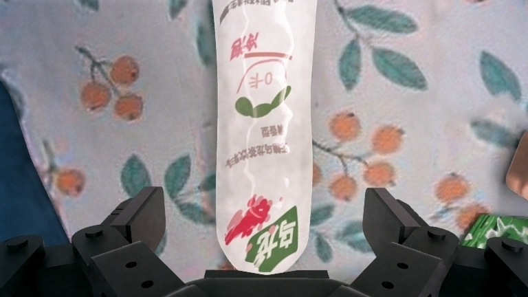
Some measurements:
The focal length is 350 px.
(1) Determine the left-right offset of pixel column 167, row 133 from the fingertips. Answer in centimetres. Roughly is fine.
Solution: 7 cm left
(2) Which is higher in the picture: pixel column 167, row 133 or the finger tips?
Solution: Pixel column 167, row 133
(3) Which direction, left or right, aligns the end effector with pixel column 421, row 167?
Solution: Right
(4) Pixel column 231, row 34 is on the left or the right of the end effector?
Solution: Left
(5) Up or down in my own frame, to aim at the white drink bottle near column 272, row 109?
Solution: Up
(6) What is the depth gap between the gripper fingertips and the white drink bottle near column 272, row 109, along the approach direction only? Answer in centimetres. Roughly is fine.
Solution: 4 cm
